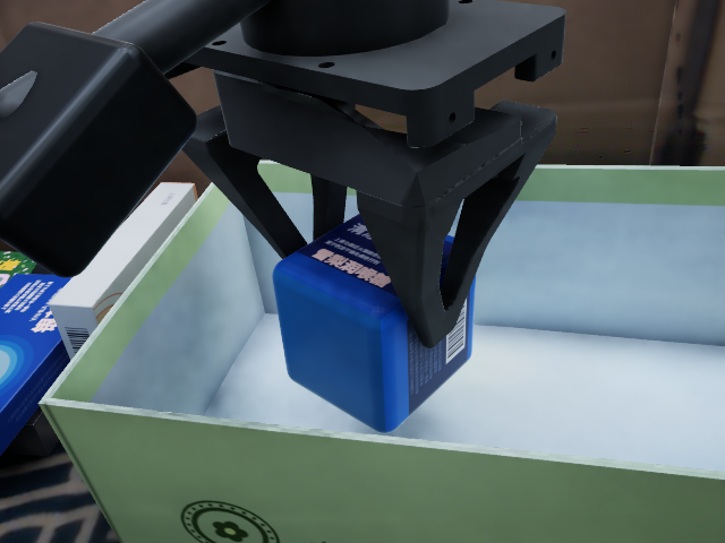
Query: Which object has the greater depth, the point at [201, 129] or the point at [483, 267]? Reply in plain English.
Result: Farther: the point at [483, 267]
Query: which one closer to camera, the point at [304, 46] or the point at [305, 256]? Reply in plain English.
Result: Closer: the point at [304, 46]
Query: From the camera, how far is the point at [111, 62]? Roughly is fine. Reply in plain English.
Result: Its depth is about 12 cm.
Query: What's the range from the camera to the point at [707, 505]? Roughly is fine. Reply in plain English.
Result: The depth is 16 cm.
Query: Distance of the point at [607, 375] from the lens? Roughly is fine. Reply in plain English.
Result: 30 cm from the camera.
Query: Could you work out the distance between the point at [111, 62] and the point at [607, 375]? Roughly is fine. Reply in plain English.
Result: roughly 26 cm
